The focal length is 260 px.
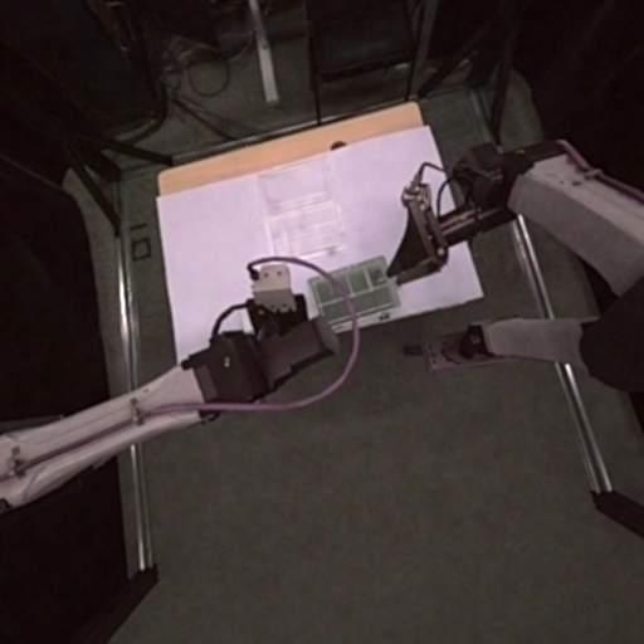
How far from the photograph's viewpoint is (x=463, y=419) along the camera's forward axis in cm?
117.6

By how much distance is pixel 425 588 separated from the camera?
43.75 inches

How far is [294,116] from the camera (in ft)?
4.777

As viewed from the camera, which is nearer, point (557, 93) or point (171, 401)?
point (171, 401)

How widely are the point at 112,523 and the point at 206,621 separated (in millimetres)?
633

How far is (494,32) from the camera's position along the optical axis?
1115 mm

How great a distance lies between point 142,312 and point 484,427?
5.965ft

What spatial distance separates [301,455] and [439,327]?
907 mm

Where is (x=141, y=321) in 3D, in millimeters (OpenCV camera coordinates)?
(-987, -3, 1401)

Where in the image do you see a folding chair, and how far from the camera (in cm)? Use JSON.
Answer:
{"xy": [362, 23], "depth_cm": 99.9}

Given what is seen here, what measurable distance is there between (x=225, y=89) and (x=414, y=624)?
287.9cm

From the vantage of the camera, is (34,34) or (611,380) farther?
(34,34)

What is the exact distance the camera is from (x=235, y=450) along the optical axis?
49.81 inches

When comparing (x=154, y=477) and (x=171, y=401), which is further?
(x=154, y=477)

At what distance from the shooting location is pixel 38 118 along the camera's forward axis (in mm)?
1082

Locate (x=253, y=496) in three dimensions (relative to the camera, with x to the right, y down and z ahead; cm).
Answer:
(-32.9, 83.6, 123.1)

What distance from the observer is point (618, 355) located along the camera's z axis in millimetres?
233

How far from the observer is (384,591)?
1.126 m
